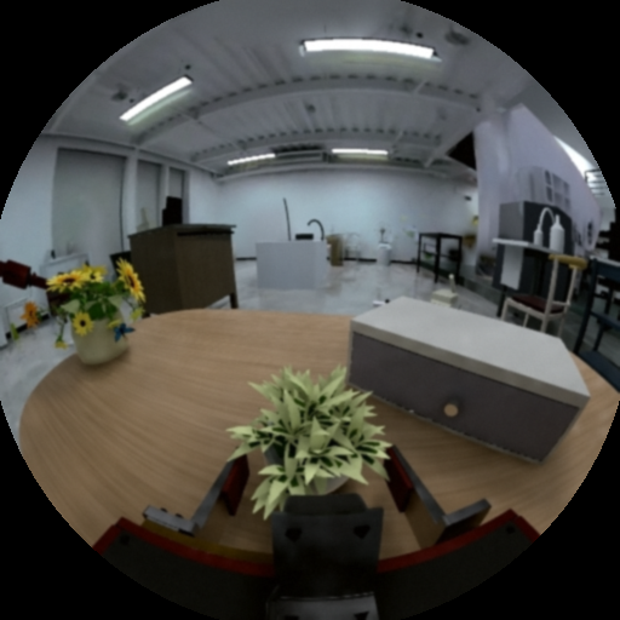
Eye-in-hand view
displacement to the potted sunflower plant near <92, 338>, fingertip origin, gripper axes
A rough figure will do.
It needs 0.34m left, 0.06m up and 0.10m forward.
The desktop storage box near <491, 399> within 0.3m of the fingers' ends?
yes
What up/down adjustment of the end effector, in its own frame, centers it on the spot at pixel <173, 325>? A rough figure will do.
0.07m up in the tool frame.
does the gripper need to shift left to line up with the spot at pixel <130, 411>
yes
State whether the spot at pixel <173, 325> appears left or right of the gripper.
Going by the photo, left.
gripper to the spot at pixel <241, 360>: go left or go right?
My answer: left.
How far does the TCP still need to travel forward to reach the level of the spot at pixel <173, 325>? A rough figure will do.
Still 0.29m.
